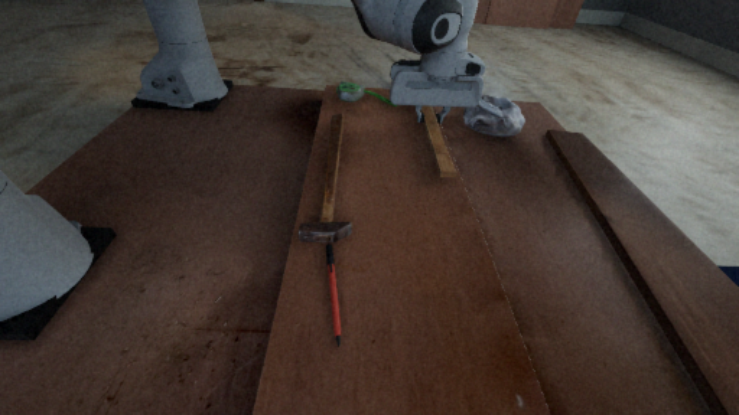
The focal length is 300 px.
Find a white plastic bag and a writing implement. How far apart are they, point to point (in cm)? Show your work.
White plastic bag: pixel (501, 115), depth ≈ 79.2 cm
Writing implement: pixel (329, 260), depth ≈ 42.1 cm
Offset across the image ≈ 50.5 cm
Depth offset = 79.2 - 42.1 = 37.1 cm
Total distance = √(offset across the image² + depth offset²) = √(50.5² + 37.1²) = 62.7 cm
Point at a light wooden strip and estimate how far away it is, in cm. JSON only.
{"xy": [430, 118], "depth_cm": 71.4}
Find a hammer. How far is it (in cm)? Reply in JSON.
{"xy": [311, 229], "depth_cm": 44.7}
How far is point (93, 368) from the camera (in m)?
0.354
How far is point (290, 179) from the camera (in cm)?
62.7
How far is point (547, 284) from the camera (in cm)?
47.6
